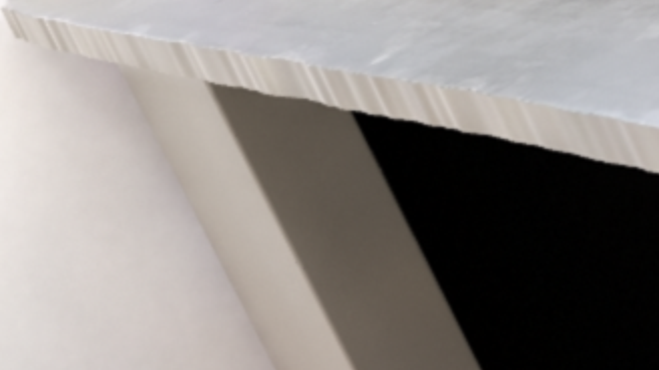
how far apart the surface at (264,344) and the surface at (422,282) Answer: approximately 0.37 metres
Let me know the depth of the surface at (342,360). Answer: approximately 4.22 metres
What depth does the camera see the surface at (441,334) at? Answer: approximately 4.23 metres
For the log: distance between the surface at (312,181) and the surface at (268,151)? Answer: approximately 0.06 metres
